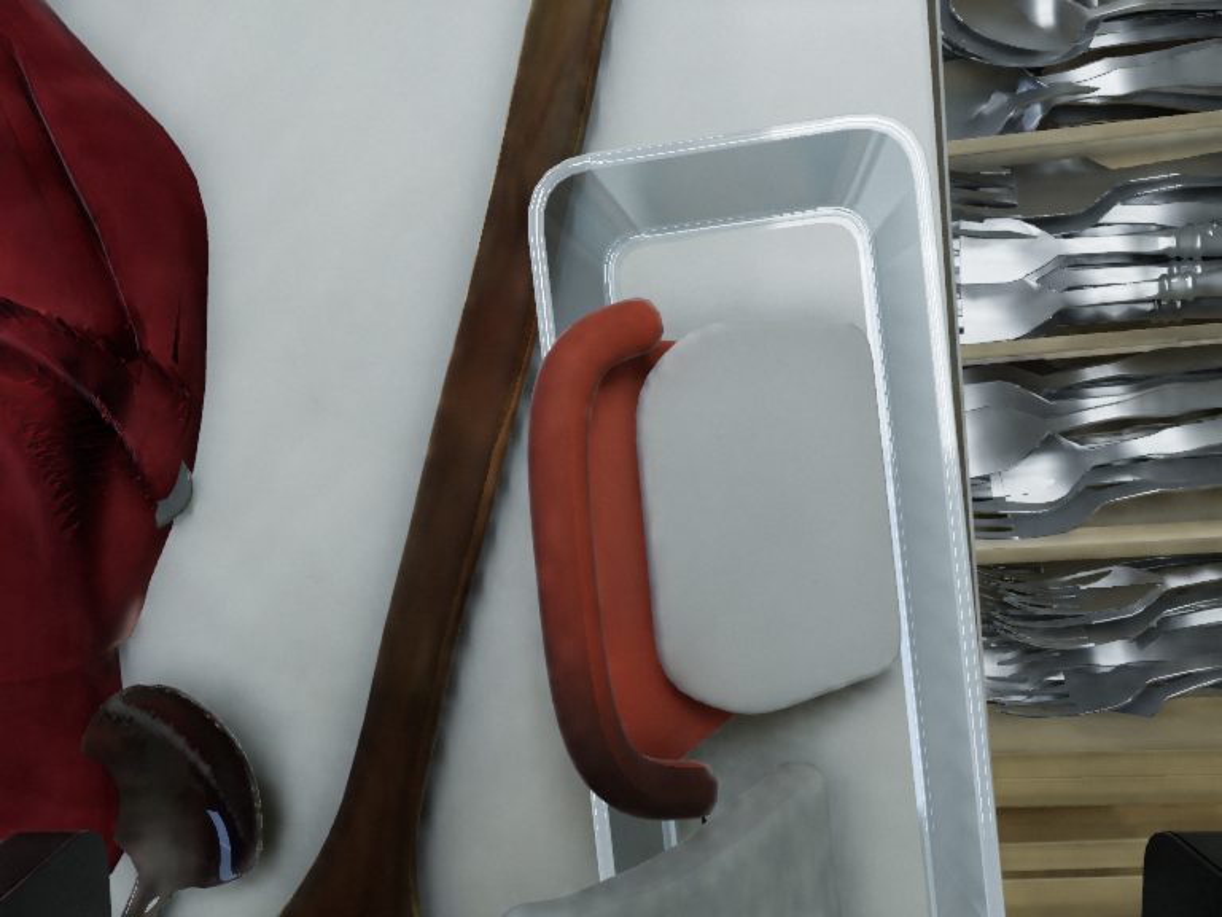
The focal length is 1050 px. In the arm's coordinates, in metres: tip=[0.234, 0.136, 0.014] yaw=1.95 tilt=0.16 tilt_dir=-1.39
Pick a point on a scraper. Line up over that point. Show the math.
Scraper: pixel (756, 628)
Going straight down, the gripper lands at: (688, 673)
Offset right in the image ≈ 0.011 m
Offset up in the image ≈ 0.006 m
Image right, in the arm's axes = (cos(yaw), sin(yaw)) = (cos(1.95), sin(1.95)) = (-0.370, 0.929)
Image up, in the arm's axes = (-sin(yaw), cos(yaw)) = (-0.929, -0.370)
Move = offset right · image right + offset up · image up = 0.011 · (-0.370, 0.929) + 0.006 · (-0.929, -0.370) = (-0.010, 0.008) m
Goal = tip + move = (0.234, 0.136) + (-0.010, 0.008) = (0.224, 0.144) m
Length of the move = √((-0.010)² + 0.008²) = 0.013 m
Lined up before the move (within 0.02 m)? 0.013 < 0.02, so yes
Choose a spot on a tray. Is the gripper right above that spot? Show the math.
Tray: pixel (572, 263)
Going straight down, the gripper lands at: (688, 673)
Offset right in the image ≈ -0.021 m
Offset up in the image ≈ 0.070 m
Image right, in the arm's axes = (cos(yaw), sin(yaw)) = (cos(1.95), sin(1.95)) = (-0.370, 0.929)
Image up, in the arm's axes = (-sin(yaw), cos(yaw)) = (-0.929, -0.370)
Move = offset right · image right + offset up · image up = -0.021 · (-0.370, 0.929) + 0.070 · (-0.929, -0.370) = (-0.057, -0.045) m
Goal = tip + move = (0.234, 0.136) + (-0.057, -0.045) = (0.177, 0.091) m
Length of the move = √((-0.057)² + (-0.045)²) = 0.073 m
Lined up (within 0.02 m)? 0.073 ≥ 0.02, so no
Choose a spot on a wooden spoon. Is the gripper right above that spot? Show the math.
Wooden spoon: pixel (497, 330)
Going straight down, the gripper lands at: (688, 673)
Offset right in the image ≈ -0.040 m
Offset up in the image ≈ 0.060 m
Image right, in the arm's axes = (cos(yaw), sin(yaw)) = (cos(1.95), sin(1.95)) = (-0.370, 0.929)
Image up, in the arm's axes = (-sin(yaw), cos(yaw)) = (-0.929, -0.370)
Move = offset right · image right + offset up · image up = -0.040 · (-0.370, 0.929) + 0.060 · (-0.929, -0.370) = (-0.041, -0.059) m
Goal = tip + move = (0.234, 0.136) + (-0.041, -0.059) = (0.193, 0.077) m
Length of the move = √((-0.041)² + (-0.059)²) = 0.072 m
Lined up (within 0.02 m)? 0.072 ≥ 0.02, so no
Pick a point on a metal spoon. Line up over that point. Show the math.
Metal spoon: pixel (218, 835)
Going straight down, the gripper lands at: (688, 673)
Offset right in the image ≈ -0.105 m
Offset up in the image ≈ -0.047 m
Image right, in the arm's axes = (cos(yaw), sin(yaw)) = (cos(1.95), sin(1.95)) = (-0.370, 0.929)
Image up, in the arm's axes = (-sin(yaw), cos(yaw)) = (-0.929, -0.370)
Move = offset right · image right + offset up · image up = -0.105 · (-0.370, 0.929) + (-0.047) · (-0.929, -0.370) = (0.083, -0.080) m
Goal = tip + move = (0.234, 0.136) + (0.083, -0.080) = (0.317, 0.056) m
Length of the move = √(0.083² + (-0.080)²) = 0.115 m
Lined up before the move (within 0.02 m)? 0.115 ≥ 0.02, so no
